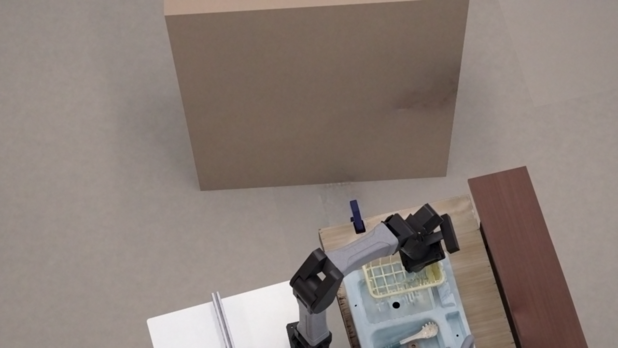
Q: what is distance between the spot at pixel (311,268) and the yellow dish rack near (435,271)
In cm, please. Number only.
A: 47
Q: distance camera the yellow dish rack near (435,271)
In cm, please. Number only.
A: 448
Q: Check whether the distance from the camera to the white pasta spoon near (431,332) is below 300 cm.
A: No
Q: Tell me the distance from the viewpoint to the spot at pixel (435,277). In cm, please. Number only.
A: 448
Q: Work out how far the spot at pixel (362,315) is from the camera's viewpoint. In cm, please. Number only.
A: 449
